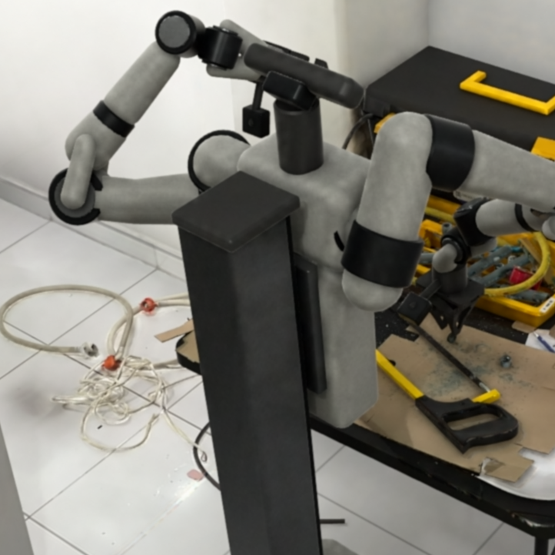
point (493, 238) → the yellow hacksaw located at (486, 433) length (meters): 0.30
the yellow hacksaw located at (486, 433) camera depth (meters): 2.05
point (552, 363) depth from viewpoint (meters): 2.19
point-to-point distance point (186, 359)–point (280, 518) (meters): 0.44
spatial distance point (303, 543) to point (392, 333) (meters): 0.45
